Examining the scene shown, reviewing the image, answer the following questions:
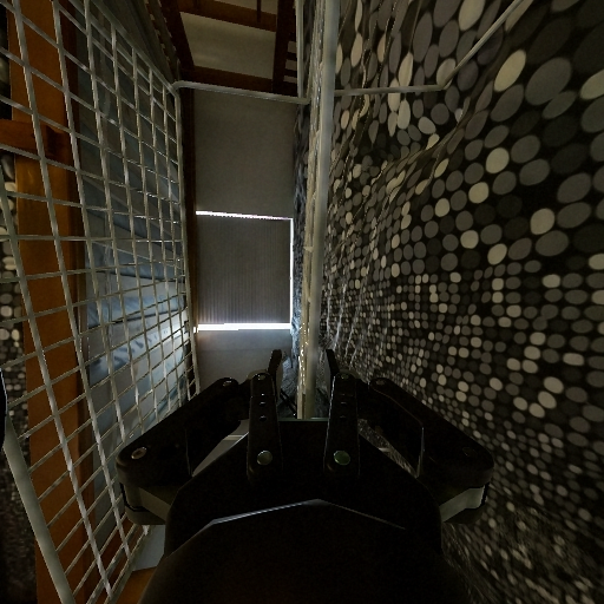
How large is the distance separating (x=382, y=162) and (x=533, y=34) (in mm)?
326

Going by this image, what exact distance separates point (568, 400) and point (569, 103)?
0.816ft

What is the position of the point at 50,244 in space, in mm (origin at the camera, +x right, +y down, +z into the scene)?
(-522, -118, 475)

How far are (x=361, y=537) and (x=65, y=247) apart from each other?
689mm

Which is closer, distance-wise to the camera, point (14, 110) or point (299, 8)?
point (299, 8)

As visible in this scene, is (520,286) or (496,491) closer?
(520,286)

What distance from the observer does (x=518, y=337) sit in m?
0.23

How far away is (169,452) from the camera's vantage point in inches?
3.40

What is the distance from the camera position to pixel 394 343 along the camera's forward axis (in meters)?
0.41

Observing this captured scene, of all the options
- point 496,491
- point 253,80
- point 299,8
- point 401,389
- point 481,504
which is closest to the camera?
point 481,504

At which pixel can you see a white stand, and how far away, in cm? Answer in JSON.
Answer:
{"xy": [19, 465], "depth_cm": 15.3}

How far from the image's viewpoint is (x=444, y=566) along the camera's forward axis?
46 millimetres

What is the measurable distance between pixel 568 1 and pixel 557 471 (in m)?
0.40

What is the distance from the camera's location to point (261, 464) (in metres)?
0.07

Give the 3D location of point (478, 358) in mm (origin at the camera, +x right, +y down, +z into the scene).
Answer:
(204, 65, 265)

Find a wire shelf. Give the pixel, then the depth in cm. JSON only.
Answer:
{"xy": [315, 249], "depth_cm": 12.0}

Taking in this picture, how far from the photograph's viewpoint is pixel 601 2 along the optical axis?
0.17m

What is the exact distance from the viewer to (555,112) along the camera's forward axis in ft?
0.64

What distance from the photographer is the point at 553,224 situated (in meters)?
0.20
